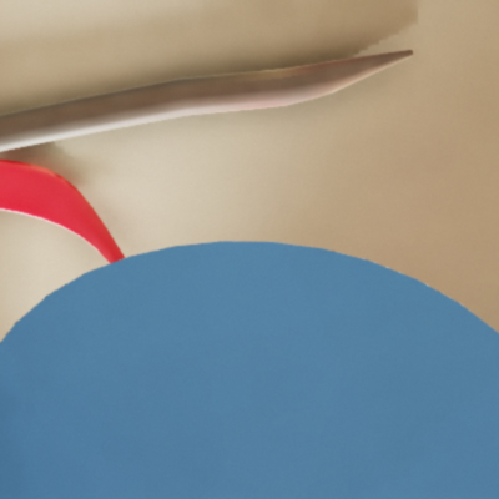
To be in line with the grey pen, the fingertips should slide 0.038 meters left.
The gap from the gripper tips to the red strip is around 0.080 meters.
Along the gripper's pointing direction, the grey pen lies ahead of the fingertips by 0.060 meters.
